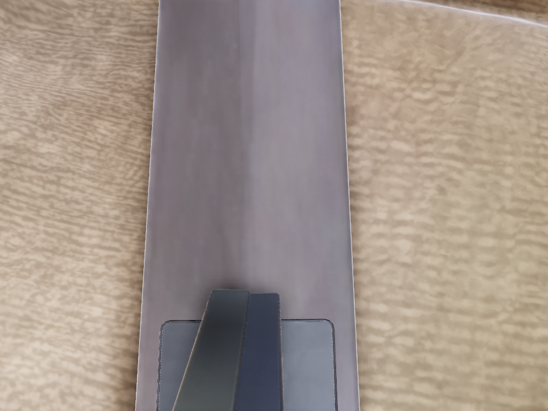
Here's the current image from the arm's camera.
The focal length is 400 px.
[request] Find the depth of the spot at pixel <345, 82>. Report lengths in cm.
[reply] 12.0 cm
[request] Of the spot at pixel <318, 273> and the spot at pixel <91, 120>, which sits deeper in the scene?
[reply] The spot at pixel <91, 120>
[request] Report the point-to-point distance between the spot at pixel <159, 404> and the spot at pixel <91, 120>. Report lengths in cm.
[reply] 7.9 cm
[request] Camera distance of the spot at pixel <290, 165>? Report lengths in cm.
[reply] 9.3 cm
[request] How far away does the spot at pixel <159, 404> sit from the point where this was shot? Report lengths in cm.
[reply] 8.4 cm
